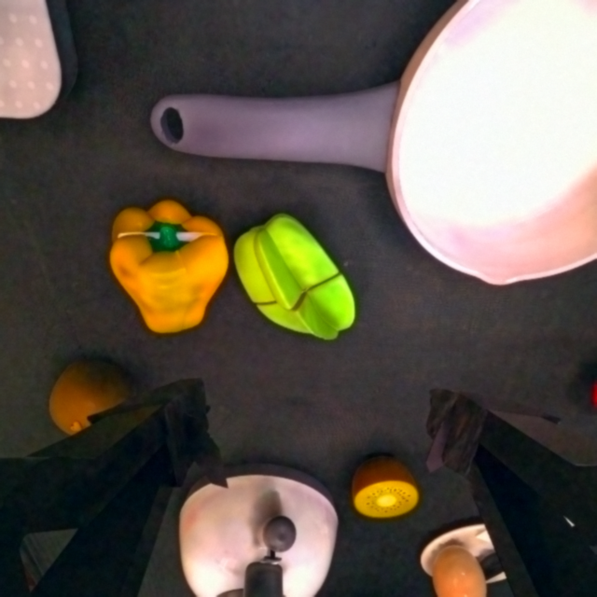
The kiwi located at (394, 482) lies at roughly 272 mm from the camera.
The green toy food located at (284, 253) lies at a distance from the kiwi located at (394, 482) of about 184 mm.
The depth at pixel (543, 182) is 189 mm.
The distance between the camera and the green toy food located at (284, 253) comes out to 181 mm.
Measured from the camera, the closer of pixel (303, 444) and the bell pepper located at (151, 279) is the bell pepper located at (151, 279).
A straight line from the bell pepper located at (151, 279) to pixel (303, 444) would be 185 mm long.
